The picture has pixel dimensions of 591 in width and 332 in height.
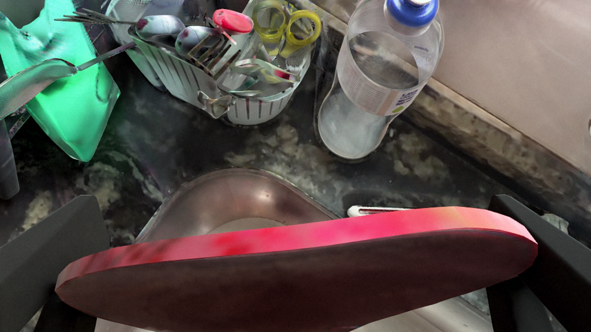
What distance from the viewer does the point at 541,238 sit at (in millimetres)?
84

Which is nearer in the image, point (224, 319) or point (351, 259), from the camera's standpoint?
point (351, 259)

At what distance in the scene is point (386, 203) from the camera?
0.48 metres

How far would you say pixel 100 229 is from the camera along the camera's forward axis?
4.16 inches

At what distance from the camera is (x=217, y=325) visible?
120 mm

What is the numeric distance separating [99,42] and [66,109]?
0.15 metres

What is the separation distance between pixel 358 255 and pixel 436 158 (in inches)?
16.89

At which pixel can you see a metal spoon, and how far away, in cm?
[36, 82], 34.7 cm

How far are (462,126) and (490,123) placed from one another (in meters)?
0.03

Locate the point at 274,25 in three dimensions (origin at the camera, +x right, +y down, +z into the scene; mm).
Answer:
(-18, -122, 465)

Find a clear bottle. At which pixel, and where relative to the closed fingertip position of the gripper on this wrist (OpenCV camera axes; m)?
(365,110), offset (0.048, -0.048, 0.260)

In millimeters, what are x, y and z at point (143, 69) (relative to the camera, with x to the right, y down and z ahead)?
(-129, -82, 456)

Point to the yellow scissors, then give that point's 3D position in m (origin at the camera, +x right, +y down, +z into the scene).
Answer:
[269, 40], at (-0.021, -0.100, 0.426)

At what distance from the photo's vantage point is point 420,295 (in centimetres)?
11.1

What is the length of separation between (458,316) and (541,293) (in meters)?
0.45

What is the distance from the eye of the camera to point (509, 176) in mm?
467

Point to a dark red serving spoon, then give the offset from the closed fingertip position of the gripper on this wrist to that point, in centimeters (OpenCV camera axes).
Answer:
(208, 290), offset (-1.6, 1.2, -1.1)

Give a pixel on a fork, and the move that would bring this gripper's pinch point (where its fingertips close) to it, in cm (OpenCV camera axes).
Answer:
(90,18), offset (-12.7, -10.2, 22.6)

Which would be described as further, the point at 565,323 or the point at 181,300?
the point at 181,300

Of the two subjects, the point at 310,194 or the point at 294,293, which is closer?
the point at 294,293

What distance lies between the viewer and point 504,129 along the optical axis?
0.45 m

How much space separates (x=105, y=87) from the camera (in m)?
0.41
